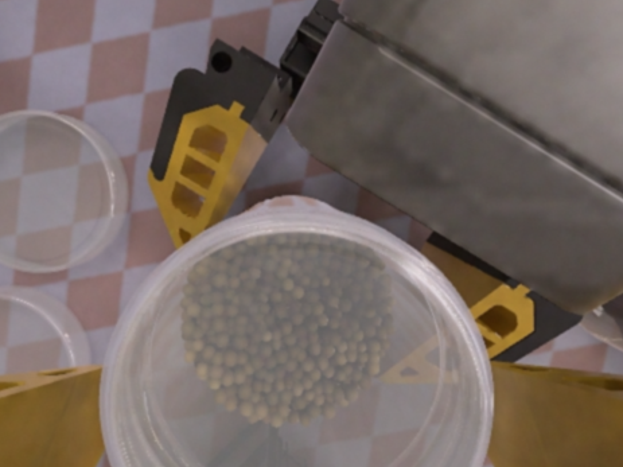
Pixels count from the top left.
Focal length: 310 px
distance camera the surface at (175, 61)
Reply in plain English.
The camera is separated from the surface at (175, 61) by 15.4 cm.

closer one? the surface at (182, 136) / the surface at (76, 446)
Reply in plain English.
Looking at the surface at (182, 136) and the surface at (76, 446), what sits nearer the lens is the surface at (76, 446).

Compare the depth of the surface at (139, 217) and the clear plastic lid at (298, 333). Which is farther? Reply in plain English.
Seen from the camera, of the surface at (139, 217) and the clear plastic lid at (298, 333) the further one is the surface at (139, 217).

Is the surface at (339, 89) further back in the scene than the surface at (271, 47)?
nope

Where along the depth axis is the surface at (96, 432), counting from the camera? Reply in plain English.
The camera is separated from the surface at (96, 432) by 6.9 cm.

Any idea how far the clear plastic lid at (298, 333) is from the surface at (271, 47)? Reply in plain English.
A string stretched from the clear plastic lid at (298, 333) to the surface at (271, 47) would measure 15.1 cm.

